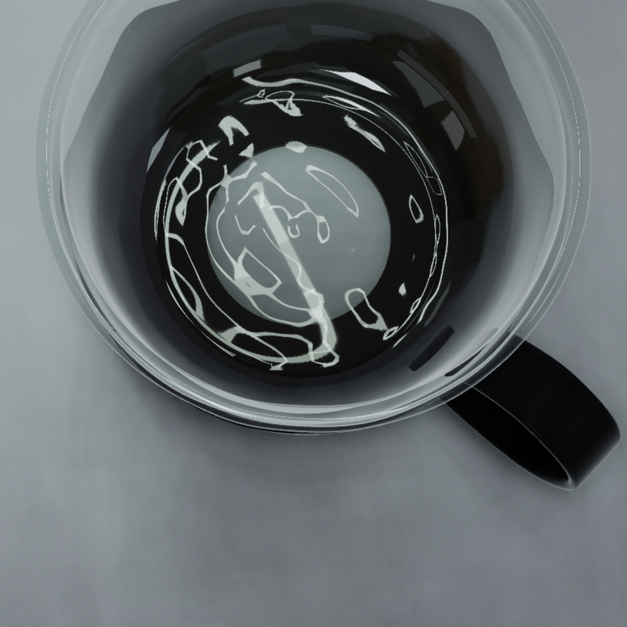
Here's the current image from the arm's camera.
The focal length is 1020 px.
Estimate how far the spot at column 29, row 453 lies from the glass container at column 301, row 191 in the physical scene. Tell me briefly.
Close to 3 inches.

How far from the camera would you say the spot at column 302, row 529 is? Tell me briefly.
That's 7 inches.

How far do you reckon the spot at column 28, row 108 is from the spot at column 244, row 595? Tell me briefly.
About 4 inches, straight-line.

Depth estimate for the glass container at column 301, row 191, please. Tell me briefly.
Close to 7 inches.

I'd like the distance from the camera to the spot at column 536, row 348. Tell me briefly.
It's 6 inches away.

